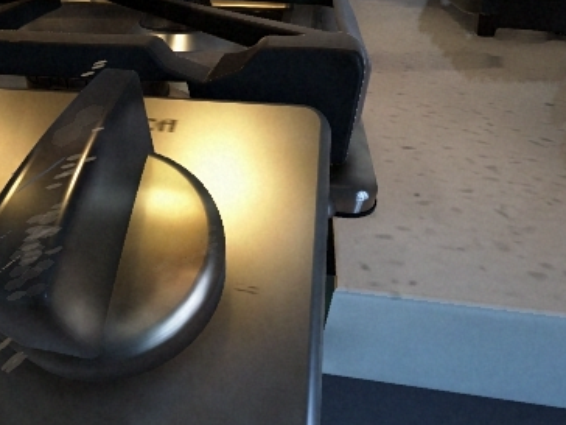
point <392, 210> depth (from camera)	0.154 meters
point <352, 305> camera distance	0.120 meters
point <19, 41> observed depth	0.135 meters
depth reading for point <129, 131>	0.079 meters
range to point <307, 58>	0.138 meters
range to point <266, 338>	0.085 meters
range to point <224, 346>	0.083 meters
